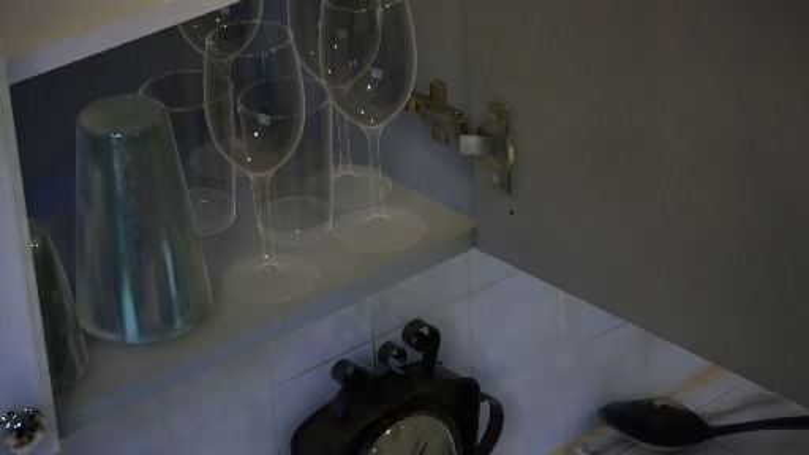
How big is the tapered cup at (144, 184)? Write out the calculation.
True size ~ 16.2 cm
Opposite edges: (144, 96), (144, 342)
Apparent size = 342 - 96 = 246 px
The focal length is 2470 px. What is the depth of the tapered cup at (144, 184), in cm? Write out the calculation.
Depth = focal length * true size / apparent size = 2470 * 16.2 / 246 = 162.7 cm
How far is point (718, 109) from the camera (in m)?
1.516
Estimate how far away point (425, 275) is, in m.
2.167
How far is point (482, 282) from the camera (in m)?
2.219
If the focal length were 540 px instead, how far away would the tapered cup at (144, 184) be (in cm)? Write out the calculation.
Depth = focal length * true size / apparent size = 540 * 16.2 / 246 = 35.6 cm
